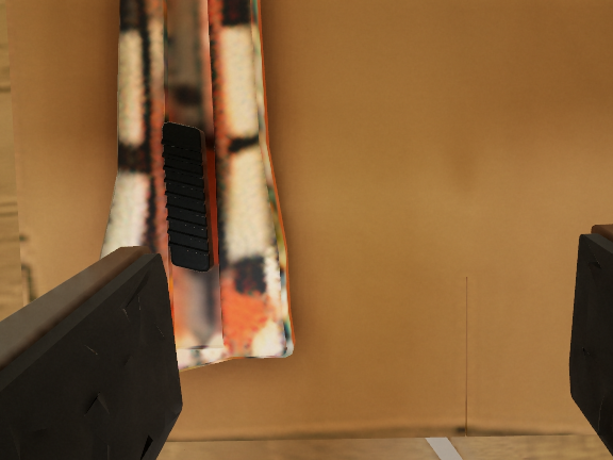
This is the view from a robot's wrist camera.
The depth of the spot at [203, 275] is 0.142 metres.
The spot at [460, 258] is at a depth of 0.148 metres.
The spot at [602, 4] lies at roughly 0.142 metres from the camera.
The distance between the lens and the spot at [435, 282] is 0.149 metres.
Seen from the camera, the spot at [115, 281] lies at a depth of 0.064 metres.
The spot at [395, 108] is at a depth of 0.146 metres.
